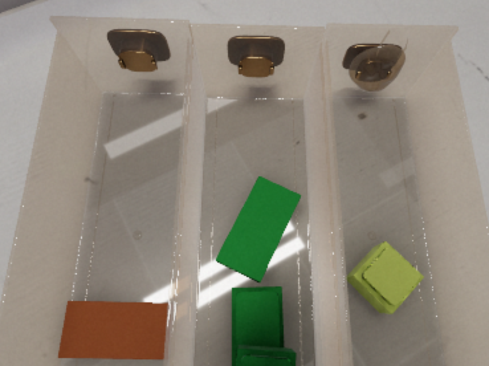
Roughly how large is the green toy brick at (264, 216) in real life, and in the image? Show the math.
Physical span: about 6.4 cm
Edge pixels: (237, 272), (280, 185)
Span in the image = sqrt((280 - 237)^2 + (272 - 185)^2) = 97 px
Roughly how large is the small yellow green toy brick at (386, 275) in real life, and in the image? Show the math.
Physical span: about 3.5 cm
Edge pixels: (365, 298), (404, 257)
Span in the image = sqrt((404 - 365)^2 + (298 - 257)^2) = 57 px
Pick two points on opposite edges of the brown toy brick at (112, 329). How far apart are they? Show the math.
Physical span: about 3.2 cm
Edge pixels: (112, 359), (113, 302)
Span in the image = sqrt((113 - 112)^2 + (359 - 302)^2) = 57 px
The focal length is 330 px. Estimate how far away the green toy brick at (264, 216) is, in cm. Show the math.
Distance = focal length * physical span / span in the image = 330 * 6.4 / 97 = 21.8 cm
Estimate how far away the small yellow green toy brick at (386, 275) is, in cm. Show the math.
Distance = focal length * physical span / span in the image = 330 * 3.5 / 57 = 20.3 cm
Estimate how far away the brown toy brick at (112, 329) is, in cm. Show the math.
Distance = focal length * physical span / span in the image = 330 * 3.2 / 57 = 18.5 cm
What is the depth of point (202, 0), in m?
0.29
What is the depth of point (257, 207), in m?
0.22
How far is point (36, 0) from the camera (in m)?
0.28
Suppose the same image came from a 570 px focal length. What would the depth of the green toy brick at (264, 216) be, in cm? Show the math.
Distance = focal length * physical span / span in the image = 570 * 6.4 / 97 = 37.6 cm
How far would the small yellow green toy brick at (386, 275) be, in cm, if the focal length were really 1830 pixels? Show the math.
Distance = focal length * physical span / span in the image = 1830 * 3.5 / 57 = 112.4 cm
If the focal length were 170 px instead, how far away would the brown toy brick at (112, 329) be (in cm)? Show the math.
Distance = focal length * physical span / span in the image = 170 * 3.2 / 57 = 9.5 cm
